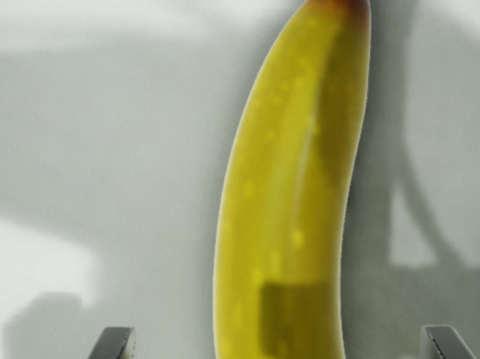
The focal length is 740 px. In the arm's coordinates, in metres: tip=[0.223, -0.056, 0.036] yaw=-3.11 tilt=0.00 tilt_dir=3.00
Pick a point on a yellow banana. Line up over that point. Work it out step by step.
Yellow banana: at (280, 185)
Spot straight below the gripper: (271, 298)
Error right in the image ≈ 0.002 m
Error up in the image ≈ 0.031 m
Image right, in the arm's axes = (cos(yaw), sin(yaw)) = (cos(-3.11), sin(-3.11)) = (-1.000, -0.032)
Image up, in the arm's axes = (-sin(yaw), cos(yaw)) = (0.032, -1.000)
Move = error right * image right + error up * image up = 0.002 * (-1.000, -0.032) + 0.031 * (0.032, -1.000) = (-0.001, -0.031) m
Goal = tip + move = (0.223, -0.056) + (-0.001, -0.031) = (0.222, -0.087) m
Distance to move = sqrt((-0.001)^2 + (-0.031)^2) = 0.031 m
Lined up already (within 0.02 m)? 0.031 >= 0.02, so no
